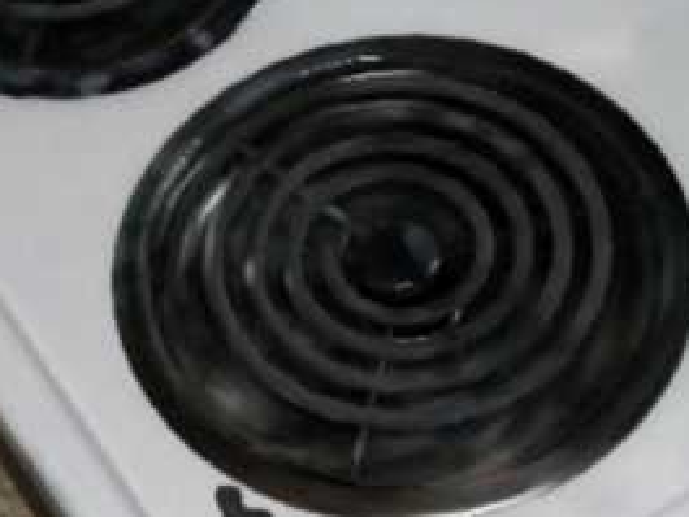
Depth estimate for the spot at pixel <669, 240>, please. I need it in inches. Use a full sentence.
The z-distance from the camera to the spot at pixel <669, 240> is 38.1 inches.
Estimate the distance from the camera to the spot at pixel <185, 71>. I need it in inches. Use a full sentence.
The distance between the lens and the spot at pixel <185, 71> is 40.7 inches.
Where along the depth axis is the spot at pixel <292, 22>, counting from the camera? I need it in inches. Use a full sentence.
The camera sees the spot at pixel <292, 22> at a depth of 41.2 inches.
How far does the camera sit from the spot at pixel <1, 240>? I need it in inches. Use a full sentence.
The distance between the camera and the spot at pixel <1, 240> comes out to 38.9 inches.
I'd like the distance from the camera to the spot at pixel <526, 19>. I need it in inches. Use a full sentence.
From the viewpoint of this photo, the spot at pixel <526, 19> is 40.9 inches away.
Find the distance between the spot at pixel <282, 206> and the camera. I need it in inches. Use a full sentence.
Measured from the camera, the spot at pixel <282, 206> is 40.1 inches away.
